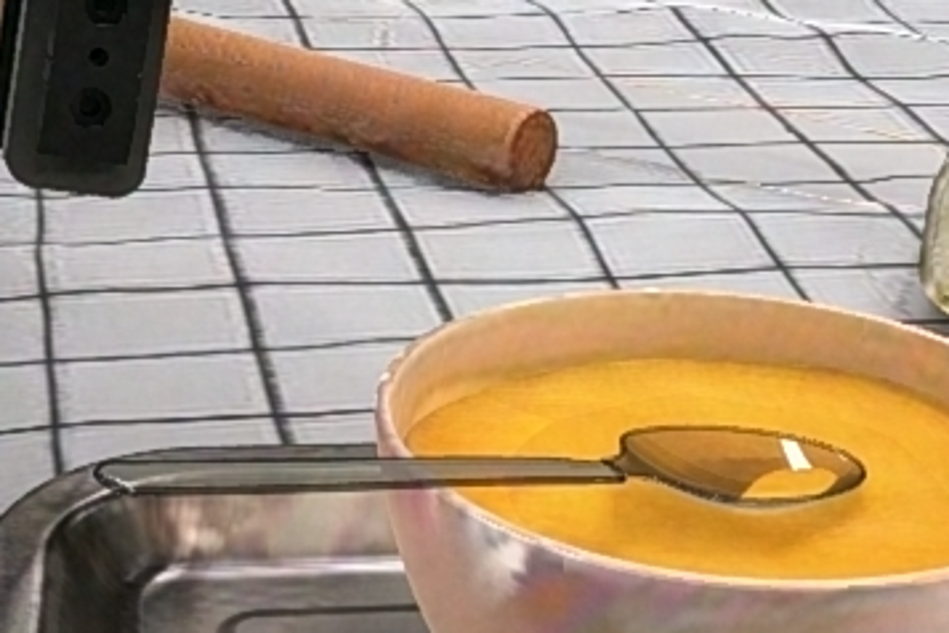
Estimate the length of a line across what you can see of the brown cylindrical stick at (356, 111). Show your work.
Actual size ~ 2.5 cm
Edge pixels: (348, 145), (368, 63)
Size in the image = sqrt((368 - 348)**2 + (145 - 63)**2) = 84 px
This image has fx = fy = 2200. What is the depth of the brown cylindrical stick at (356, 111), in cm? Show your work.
Depth = focal length * actual size / size in the image = 2200 * 2.5 / 84 = 65.5 cm
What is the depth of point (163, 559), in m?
0.411
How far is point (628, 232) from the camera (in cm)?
59.5
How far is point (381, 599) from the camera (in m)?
0.407
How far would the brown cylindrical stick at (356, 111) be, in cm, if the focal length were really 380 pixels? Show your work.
Depth = focal length * actual size / size in the image = 380 * 2.5 / 84 = 11.3 cm
